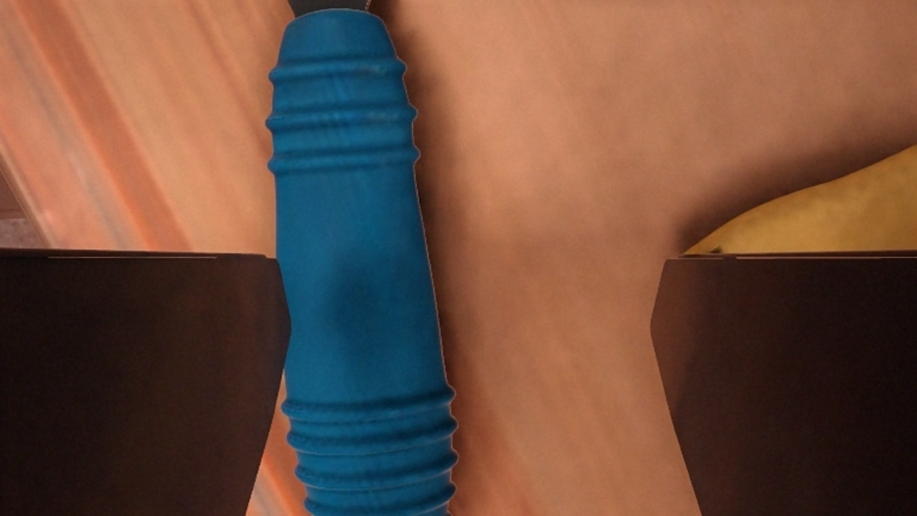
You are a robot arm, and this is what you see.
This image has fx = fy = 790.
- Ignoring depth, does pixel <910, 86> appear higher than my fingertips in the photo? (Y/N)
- Y
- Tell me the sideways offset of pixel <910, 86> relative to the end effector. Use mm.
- Right by 67 mm
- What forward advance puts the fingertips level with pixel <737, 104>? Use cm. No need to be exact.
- 4 cm
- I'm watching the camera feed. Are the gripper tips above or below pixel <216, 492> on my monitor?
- Above
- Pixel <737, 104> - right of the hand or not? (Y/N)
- Y
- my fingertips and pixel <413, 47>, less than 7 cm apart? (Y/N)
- Y
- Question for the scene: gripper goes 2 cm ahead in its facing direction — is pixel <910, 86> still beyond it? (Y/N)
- Y
